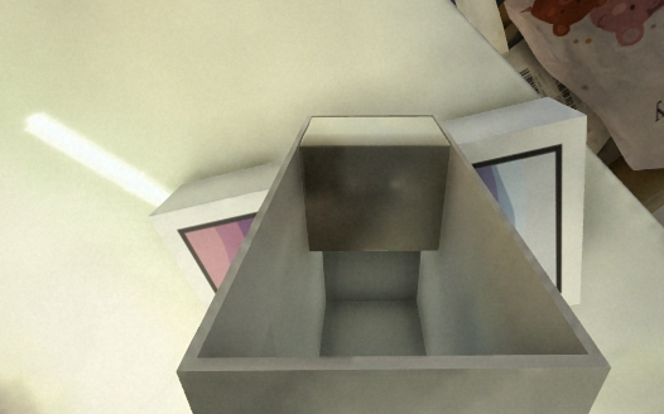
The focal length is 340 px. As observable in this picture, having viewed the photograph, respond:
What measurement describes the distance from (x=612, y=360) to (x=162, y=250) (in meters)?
0.290

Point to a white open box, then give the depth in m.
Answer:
(385,275), 0.124 m

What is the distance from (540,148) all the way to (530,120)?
0.011m

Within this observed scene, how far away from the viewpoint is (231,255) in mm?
159

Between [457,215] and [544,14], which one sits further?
[544,14]

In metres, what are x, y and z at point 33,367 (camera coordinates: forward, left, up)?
(0.263, 0.197, -0.106)

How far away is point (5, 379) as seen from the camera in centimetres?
27.1

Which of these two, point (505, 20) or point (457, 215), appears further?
point (505, 20)

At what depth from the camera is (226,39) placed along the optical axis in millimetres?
139

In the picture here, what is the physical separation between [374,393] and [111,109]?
0.173 meters

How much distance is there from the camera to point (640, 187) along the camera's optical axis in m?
0.283

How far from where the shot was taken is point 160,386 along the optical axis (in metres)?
0.265

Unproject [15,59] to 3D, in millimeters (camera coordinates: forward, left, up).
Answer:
(152, 130, 62)

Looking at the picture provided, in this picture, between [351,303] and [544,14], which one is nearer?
[351,303]

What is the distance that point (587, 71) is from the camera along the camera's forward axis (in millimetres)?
242

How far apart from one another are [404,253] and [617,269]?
151 mm

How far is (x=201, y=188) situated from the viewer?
16.2cm

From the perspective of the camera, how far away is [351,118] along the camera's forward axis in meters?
0.093
